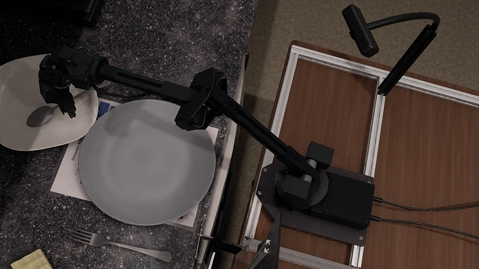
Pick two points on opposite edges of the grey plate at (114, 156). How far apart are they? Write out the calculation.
Physical size ≈ 26.5 cm
Edge pixels: (96, 120), (195, 206)
Size in the image = √((195 - 96)² + (206 - 120)²) = 131 px
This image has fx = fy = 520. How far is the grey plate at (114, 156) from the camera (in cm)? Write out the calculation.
Depth = focal length × physical size / size in the image = 520 × 26.5 / 131 = 105.2 cm
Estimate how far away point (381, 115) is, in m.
1.15
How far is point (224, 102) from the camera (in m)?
0.81
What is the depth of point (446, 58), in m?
2.39
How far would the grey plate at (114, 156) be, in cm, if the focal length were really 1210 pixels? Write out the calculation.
Depth = focal length × physical size / size in the image = 1210 × 26.5 / 131 = 244.8 cm
